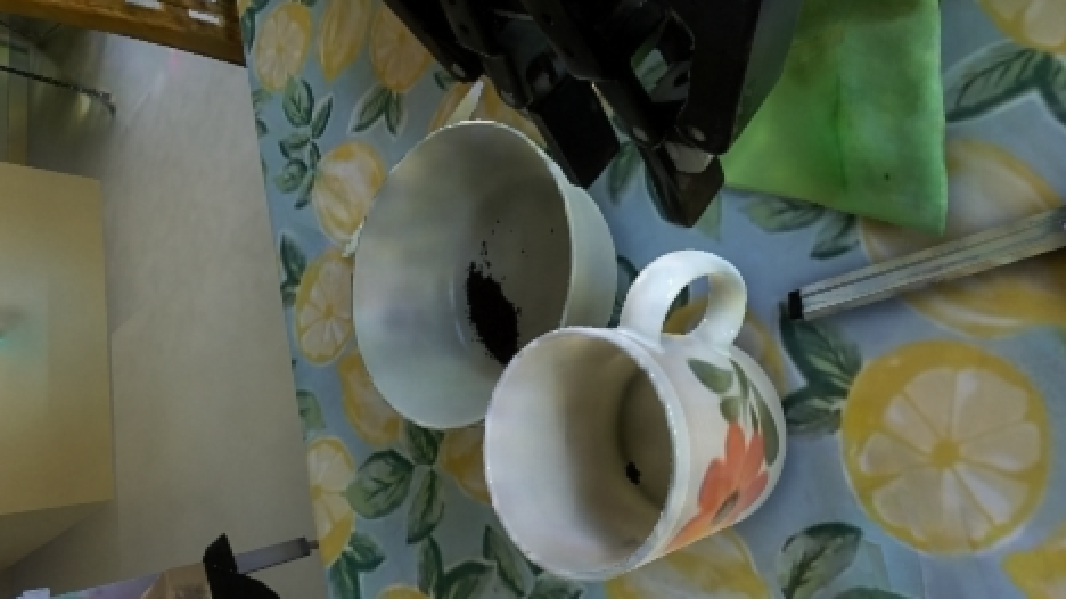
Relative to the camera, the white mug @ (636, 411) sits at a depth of 33.1 cm.
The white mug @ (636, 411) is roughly 8.0 cm across.
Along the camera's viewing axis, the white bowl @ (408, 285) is 39.4 cm out.
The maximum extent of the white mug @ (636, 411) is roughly 11.8 cm.
